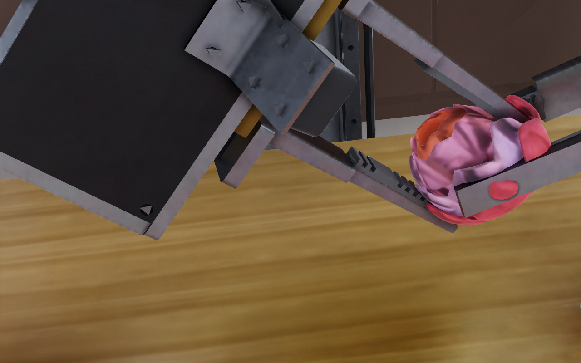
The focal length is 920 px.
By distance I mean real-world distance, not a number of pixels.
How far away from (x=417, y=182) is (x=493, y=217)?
35 mm

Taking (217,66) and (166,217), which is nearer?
(217,66)

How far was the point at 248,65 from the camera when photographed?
296 millimetres

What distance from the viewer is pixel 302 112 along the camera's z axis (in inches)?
11.12

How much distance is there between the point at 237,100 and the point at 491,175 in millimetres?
100

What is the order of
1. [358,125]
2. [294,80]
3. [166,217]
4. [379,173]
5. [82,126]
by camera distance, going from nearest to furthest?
[294,80]
[82,126]
[166,217]
[379,173]
[358,125]

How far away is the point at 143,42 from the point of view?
293mm

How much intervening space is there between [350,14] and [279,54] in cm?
3.4

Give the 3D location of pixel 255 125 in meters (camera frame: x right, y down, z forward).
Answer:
(-0.012, -0.020, 0.323)

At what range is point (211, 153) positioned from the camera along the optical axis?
0.316 metres

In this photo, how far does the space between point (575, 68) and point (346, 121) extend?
560 millimetres

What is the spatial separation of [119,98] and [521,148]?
0.149m

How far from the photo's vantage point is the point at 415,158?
0.356 meters

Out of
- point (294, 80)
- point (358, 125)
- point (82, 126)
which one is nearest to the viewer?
point (294, 80)

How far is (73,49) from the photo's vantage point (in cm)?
28.9

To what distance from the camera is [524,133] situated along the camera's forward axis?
1.112ft

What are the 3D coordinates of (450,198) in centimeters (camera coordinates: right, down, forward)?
(6.1, 0.6, 35.0)

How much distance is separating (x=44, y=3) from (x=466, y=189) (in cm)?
16.3

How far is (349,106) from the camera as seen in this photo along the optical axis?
0.931 metres

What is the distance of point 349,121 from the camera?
3.080 ft

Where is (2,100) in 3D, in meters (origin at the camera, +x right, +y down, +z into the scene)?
(-0.092, -0.026, 0.292)

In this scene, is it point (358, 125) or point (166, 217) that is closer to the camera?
point (166, 217)

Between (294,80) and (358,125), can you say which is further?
(358,125)
